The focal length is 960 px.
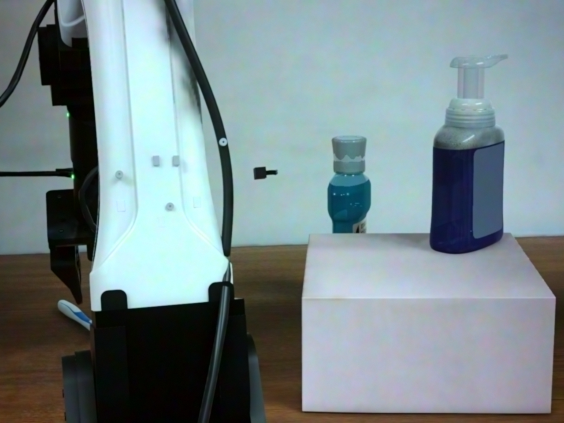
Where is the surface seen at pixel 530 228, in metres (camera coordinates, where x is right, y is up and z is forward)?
(0.317, -0.022, 1.225)

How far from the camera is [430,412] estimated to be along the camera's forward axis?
0.73 meters

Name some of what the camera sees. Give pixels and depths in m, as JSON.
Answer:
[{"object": "teal mouthwash bottle", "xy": [341, 196], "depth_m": 0.917}, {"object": "pump soap bottle", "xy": [477, 210], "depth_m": 0.816}, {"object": "white box", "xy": [496, 321], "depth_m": 0.713}]

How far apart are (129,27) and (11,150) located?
783 millimetres

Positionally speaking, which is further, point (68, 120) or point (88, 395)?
point (68, 120)

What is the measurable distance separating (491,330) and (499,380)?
0.04 m

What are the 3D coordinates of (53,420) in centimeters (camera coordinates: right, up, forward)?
(-17.5, -16.0, 73.5)

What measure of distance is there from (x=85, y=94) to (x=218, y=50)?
0.47m

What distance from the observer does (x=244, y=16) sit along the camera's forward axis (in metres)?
1.15

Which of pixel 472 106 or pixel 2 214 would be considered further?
pixel 2 214

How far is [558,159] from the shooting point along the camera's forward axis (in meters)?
1.21

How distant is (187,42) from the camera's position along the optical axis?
43.3 centimetres

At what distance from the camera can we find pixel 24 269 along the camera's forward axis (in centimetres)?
113.5

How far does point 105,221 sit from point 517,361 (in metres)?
0.40

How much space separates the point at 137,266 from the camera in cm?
42.5

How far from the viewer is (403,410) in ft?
2.40

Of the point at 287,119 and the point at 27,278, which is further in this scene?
the point at 287,119

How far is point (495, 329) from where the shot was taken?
0.71 meters
